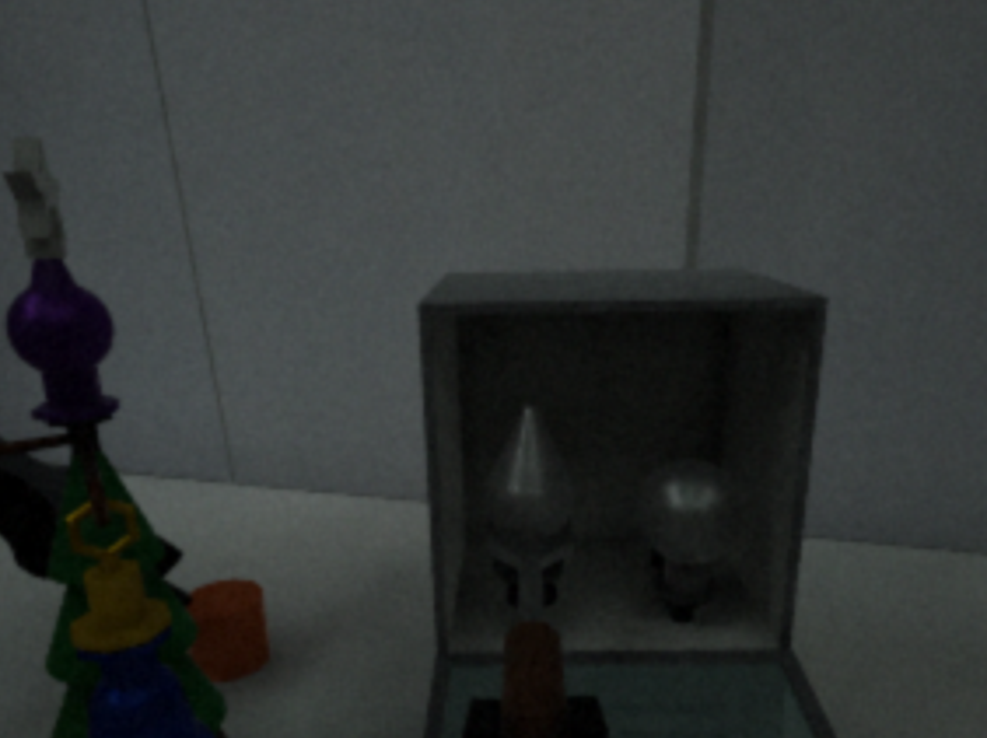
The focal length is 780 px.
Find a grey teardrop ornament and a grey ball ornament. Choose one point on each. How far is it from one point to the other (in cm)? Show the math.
Grey teardrop ornament: at (523, 466), depth ≈ 27.0 cm
Grey ball ornament: at (708, 519), depth ≈ 28.0 cm
Gap across the image ≈ 6.9 cm
Depth gap = 28.0 - 27.0 = 1.0 cm
Straight-line distance = √(gap across the image² + depth gap²) = √(6.9² + 1.0²) = 7.0 cm
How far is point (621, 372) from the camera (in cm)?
36.0
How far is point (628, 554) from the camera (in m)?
0.370
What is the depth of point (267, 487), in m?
0.704
